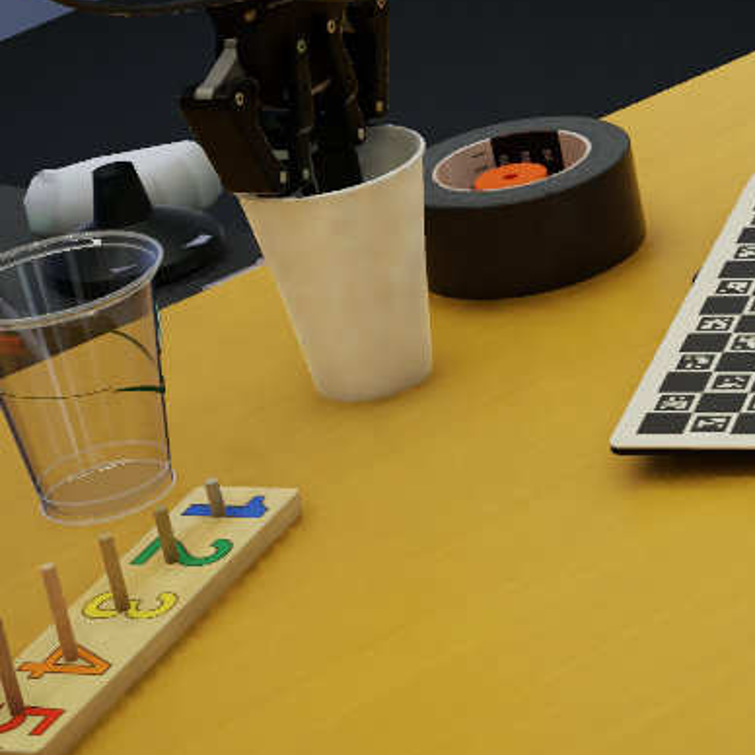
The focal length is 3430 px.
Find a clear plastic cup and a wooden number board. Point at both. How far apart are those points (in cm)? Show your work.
Clear plastic cup: pixel (104, 409), depth ≈ 145.3 cm
Wooden number board: pixel (78, 672), depth ≈ 132.2 cm
Offset across the image ≈ 9.3 cm
Depth offset = 145.3 - 132.2 = 13.1 cm
Straight-line distance = √(offset across the image² + depth offset²) = √(9.3² + 13.1²) = 16.1 cm
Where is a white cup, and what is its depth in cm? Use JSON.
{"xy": [331, 304], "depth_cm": 152.5}
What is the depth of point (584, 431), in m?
1.476
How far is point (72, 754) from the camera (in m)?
1.285
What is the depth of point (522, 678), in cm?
127.8
